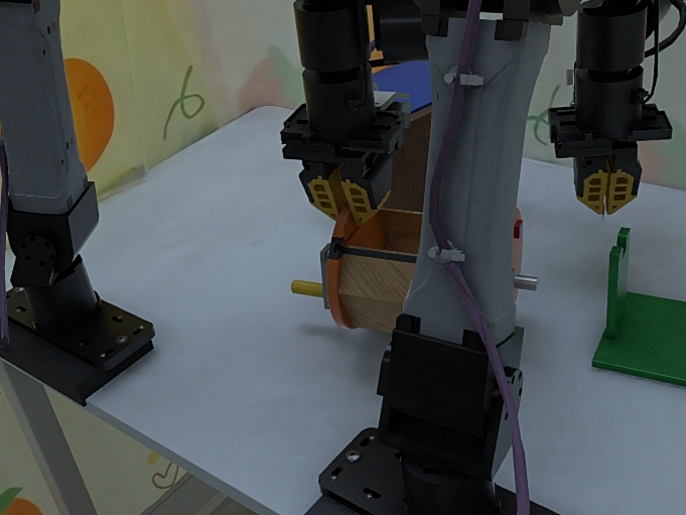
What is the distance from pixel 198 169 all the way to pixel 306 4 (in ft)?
1.879

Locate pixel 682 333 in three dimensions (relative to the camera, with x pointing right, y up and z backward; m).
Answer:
(0.302, -0.067, -0.756)

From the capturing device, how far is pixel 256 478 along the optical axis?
688 mm

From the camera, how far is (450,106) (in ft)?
1.625

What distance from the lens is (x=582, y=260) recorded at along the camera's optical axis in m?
0.882

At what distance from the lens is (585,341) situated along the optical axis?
2.546 feet

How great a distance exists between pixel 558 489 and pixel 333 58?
0.369 meters

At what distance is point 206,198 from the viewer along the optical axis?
110.6 cm

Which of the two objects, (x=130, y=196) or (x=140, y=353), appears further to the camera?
(x=130, y=196)

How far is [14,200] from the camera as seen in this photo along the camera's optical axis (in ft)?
2.486

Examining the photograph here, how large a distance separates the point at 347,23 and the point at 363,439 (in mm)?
322

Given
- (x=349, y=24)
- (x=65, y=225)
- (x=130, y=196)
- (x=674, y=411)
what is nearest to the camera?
(x=349, y=24)

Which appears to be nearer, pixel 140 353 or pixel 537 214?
pixel 140 353

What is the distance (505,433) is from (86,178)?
0.471 meters

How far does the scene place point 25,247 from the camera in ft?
2.539

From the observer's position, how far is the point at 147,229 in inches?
41.56

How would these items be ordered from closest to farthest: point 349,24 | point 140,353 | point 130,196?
point 349,24 → point 140,353 → point 130,196

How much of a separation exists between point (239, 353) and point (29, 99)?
0.302 m

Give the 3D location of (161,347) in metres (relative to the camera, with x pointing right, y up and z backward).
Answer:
(-0.182, -0.090, -0.849)

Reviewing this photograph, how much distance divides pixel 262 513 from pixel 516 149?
355 mm

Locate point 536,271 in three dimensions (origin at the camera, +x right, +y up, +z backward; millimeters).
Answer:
(200, -15, -876)

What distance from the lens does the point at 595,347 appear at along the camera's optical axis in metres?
0.767

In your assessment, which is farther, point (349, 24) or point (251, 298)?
point (251, 298)
